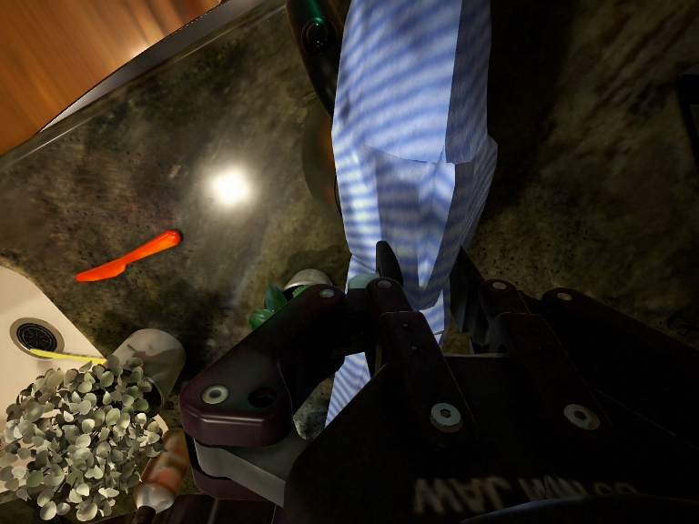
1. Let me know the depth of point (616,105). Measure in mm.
Approximately 430 millimetres
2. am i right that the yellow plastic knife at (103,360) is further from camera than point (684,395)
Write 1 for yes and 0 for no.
1
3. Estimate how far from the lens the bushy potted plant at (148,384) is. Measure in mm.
Approximately 433 millimetres
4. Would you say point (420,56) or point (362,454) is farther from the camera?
Point (420,56)
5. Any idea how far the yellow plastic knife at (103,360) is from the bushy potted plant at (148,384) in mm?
Approximately 571 millimetres
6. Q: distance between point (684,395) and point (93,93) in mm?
Approximately 607 millimetres
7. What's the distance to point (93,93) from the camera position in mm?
Approximately 481 millimetres
